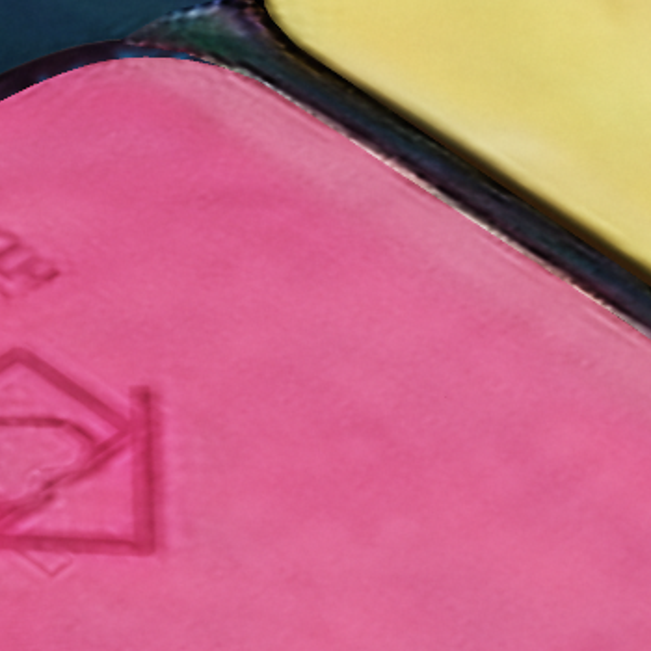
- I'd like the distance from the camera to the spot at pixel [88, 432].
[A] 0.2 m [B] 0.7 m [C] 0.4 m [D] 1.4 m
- [D] 1.4 m
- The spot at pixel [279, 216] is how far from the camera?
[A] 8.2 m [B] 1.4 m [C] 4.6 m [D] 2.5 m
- [B] 1.4 m
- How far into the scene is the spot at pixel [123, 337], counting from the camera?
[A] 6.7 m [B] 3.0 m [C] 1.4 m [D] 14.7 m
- [C] 1.4 m
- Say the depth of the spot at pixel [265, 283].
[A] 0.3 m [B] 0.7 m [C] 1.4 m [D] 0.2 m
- [C] 1.4 m
